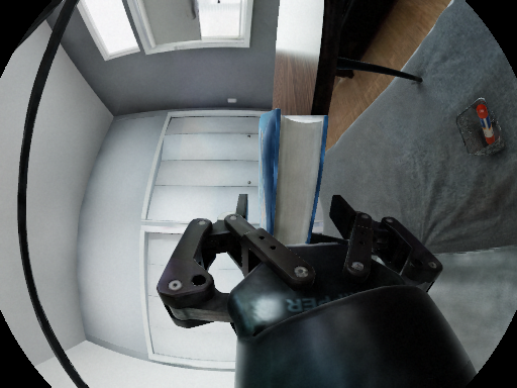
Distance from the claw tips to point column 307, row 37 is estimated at 16cm.
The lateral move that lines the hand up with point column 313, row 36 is 2cm right.
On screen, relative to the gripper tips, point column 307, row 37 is higher.
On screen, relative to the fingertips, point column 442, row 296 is lower.
